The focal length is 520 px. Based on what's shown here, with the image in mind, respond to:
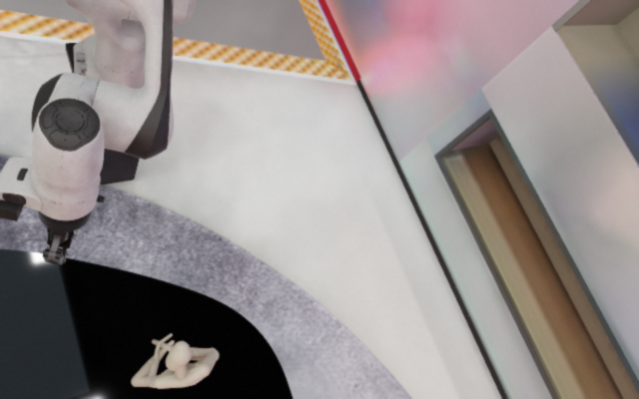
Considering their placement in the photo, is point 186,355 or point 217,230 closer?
point 186,355

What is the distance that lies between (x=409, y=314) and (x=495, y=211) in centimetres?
49.0

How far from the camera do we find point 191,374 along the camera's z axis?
0.93m

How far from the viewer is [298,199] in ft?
6.08

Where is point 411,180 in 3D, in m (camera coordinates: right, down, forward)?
(0.364, -0.077, 2.038)

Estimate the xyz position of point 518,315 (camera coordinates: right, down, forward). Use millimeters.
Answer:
(665, 388, 1726)

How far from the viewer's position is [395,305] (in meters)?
1.83

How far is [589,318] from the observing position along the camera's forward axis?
181.4 centimetres

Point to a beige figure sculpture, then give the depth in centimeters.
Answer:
[183,376], 92.3 centimeters

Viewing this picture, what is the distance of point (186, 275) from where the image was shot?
5.136ft

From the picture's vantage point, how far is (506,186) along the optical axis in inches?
77.77

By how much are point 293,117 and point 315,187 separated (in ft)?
0.99

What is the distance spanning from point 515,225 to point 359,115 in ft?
2.48

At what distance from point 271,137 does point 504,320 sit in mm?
1050

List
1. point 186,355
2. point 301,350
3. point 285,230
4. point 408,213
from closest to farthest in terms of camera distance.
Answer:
point 186,355, point 301,350, point 285,230, point 408,213

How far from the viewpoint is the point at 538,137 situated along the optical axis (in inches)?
60.23

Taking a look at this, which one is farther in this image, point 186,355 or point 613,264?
point 613,264

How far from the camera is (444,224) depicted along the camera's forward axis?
1.93m
